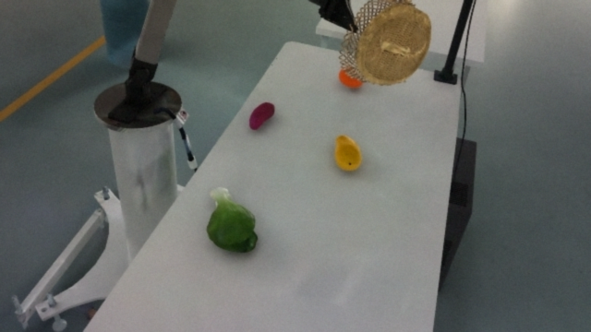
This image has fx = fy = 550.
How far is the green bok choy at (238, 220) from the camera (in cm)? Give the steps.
Actual span ≈ 9.2 cm
Endpoints: (210, 218), (254, 222)
Span in the image = √((254 - 210)² + (222 - 218)²) = 44 px
Distance = focal length × actual span / span in the image = 550 × 9.2 / 44 = 115.0 cm
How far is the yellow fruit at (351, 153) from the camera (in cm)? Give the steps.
Actual span ≈ 6.3 cm
Endpoints: (335, 153), (361, 153)
Span in the image = 361 - 335 = 26 px
Distance = focal length × actual span / span in the image = 550 × 6.3 / 26 = 133.3 cm
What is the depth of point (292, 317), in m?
1.045
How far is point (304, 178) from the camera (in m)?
1.356
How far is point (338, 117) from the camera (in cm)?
157.1
